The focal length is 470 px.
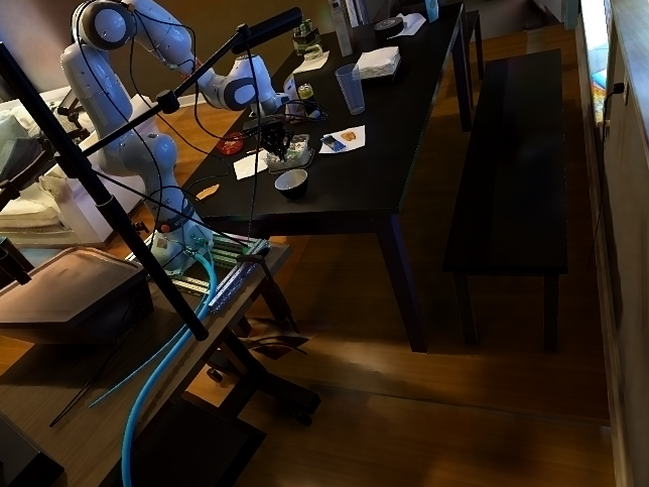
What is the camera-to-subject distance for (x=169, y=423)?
1677 millimetres

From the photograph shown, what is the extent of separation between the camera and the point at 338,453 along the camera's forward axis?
5.424 feet

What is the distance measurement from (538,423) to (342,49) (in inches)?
76.76

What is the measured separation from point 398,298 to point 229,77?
3.035 feet

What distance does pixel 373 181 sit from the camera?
1.53 m

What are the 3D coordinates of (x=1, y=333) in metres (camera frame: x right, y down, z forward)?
(-0.958, 0.266, 1.345)

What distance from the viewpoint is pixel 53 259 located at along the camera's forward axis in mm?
1423

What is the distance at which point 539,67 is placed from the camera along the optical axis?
7.806 ft

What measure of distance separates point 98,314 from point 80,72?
1.989ft

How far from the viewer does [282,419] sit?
182.0 cm

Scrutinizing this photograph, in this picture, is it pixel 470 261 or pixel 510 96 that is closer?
pixel 470 261

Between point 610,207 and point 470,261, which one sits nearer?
point 470,261

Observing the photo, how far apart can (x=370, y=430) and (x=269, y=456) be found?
15.36 inches

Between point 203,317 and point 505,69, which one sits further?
point 505,69

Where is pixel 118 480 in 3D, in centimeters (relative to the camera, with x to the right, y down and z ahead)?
(-70.5, 81.0, 155.3)

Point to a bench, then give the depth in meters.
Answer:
[510, 154], 1.909 meters

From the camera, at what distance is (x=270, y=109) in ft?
4.80

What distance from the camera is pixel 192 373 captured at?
116.9cm
